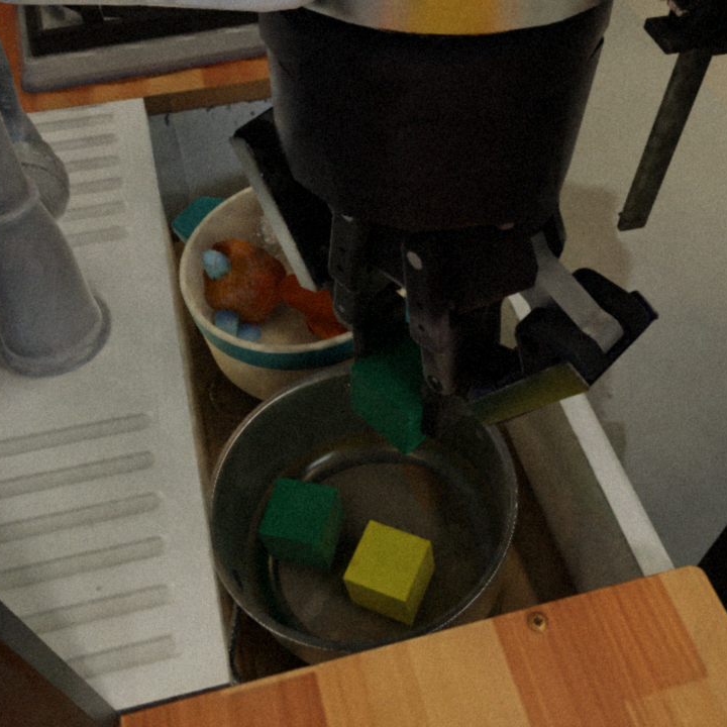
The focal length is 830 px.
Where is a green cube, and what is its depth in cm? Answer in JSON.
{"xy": [318, 513], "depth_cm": 37.4}
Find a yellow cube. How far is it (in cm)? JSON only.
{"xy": [399, 591], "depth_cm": 34.8}
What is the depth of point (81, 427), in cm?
32.5
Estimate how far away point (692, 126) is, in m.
1.374
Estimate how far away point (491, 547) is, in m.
0.385
